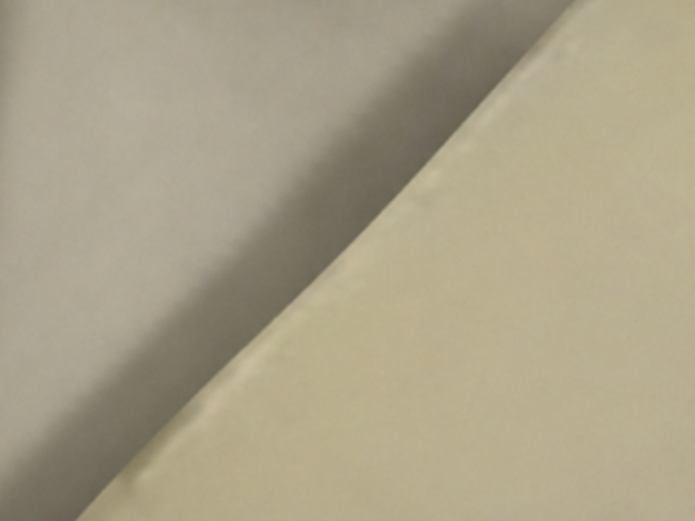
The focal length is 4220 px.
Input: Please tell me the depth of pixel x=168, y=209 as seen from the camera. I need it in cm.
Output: 68.8 cm.
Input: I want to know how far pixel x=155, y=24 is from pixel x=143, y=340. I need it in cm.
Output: 6.4 cm.
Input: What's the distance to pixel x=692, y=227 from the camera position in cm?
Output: 64.8 cm.
